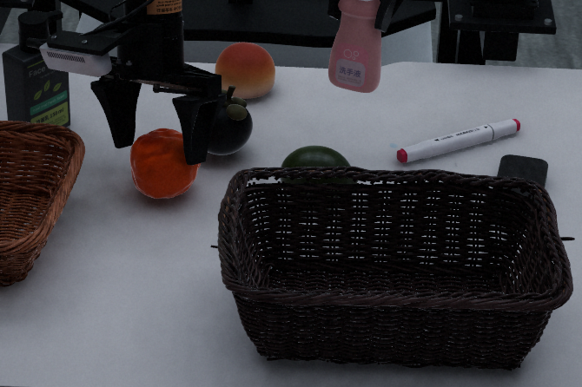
The true length of the pink bottle @ <357, 63>, not its pixel size, is 0.10 m.
For the pink bottle @ <357, 63>, the width is 0.05 m.
End to end, the dark brown wicker basket @ <461, 345> spans about 0.30 m.
From the lens, the white marker pen @ <466, 139> is about 1.73 m away.
From the pink bottle @ <357, 63> to the dark brown wicker basket @ <461, 345> it is 0.37 m.
